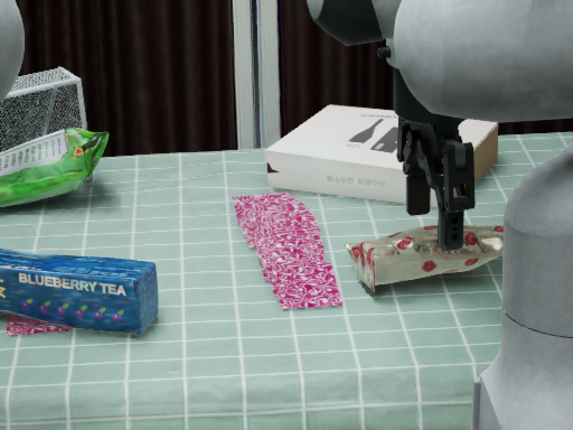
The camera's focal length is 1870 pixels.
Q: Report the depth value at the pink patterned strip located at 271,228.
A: 1.82 meters
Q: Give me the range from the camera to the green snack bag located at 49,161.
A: 1.91 meters
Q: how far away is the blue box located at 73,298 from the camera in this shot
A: 1.62 meters
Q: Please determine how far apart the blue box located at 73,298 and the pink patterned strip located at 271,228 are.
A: 0.27 meters
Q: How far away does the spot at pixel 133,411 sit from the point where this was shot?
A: 1.51 meters
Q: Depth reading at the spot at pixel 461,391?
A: 1.52 meters
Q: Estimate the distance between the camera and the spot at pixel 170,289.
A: 1.71 meters
